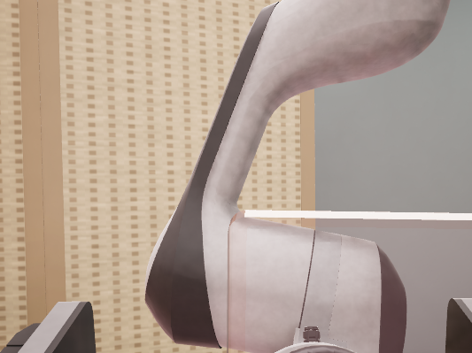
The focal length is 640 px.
Distance from the fingertips to the spot at pixel (158,303): 296 mm.
The move that takes the tool tip to the spot at pixel (332,41), in its own frame, is 47 mm to the right, 68 mm up and 315 mm forward.
To reach the spot at pixel (174,248), the hand has to go left.
